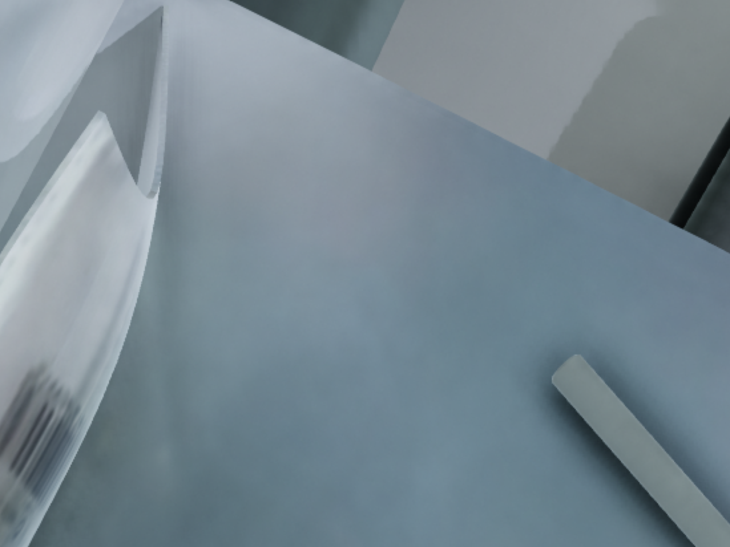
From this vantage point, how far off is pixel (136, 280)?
I'd say 35.0 cm.
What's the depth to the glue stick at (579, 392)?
Roughly 39.9 cm.
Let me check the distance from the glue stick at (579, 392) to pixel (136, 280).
About 9.2 cm.
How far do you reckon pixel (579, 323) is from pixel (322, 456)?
It's about 5.6 cm.
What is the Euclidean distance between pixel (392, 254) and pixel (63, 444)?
The distance is about 9.7 cm.
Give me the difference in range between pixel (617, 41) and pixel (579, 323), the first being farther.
92.1 cm.
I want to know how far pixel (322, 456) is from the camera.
About 39.3 cm.
